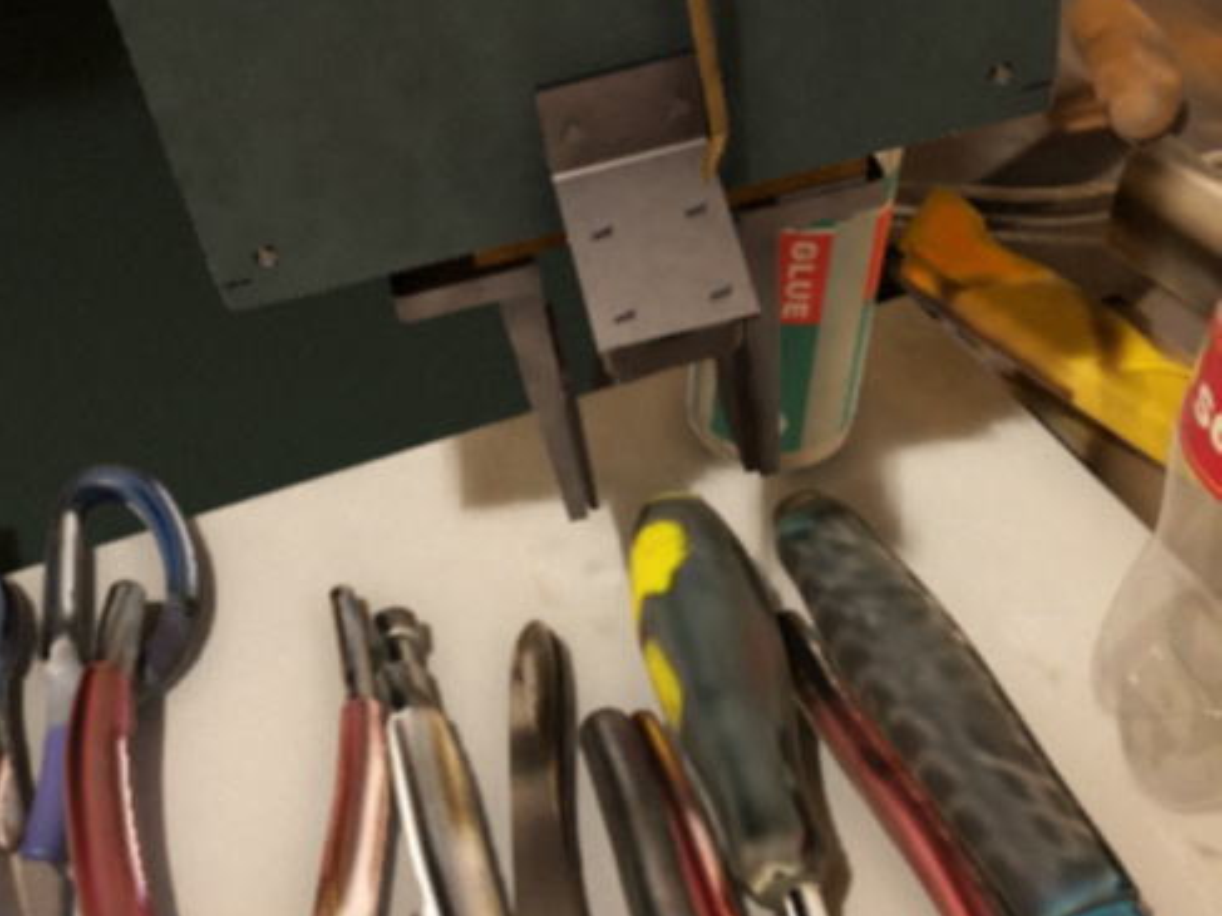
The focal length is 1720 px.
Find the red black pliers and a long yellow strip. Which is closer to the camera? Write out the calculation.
Red black pliers: at (653, 821), depth ≈ 34.8 cm
Long yellow strip: at (1132, 385), depth ≈ 41.0 cm
Depths: 34.8 < 41.0
Answer: red black pliers
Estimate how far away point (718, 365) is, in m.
0.37
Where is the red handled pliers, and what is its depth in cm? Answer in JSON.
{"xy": [94, 819], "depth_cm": 35.3}
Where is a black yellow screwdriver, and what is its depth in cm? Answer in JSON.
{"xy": [713, 698], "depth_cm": 35.5}
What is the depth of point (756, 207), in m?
0.31
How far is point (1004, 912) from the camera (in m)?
0.33
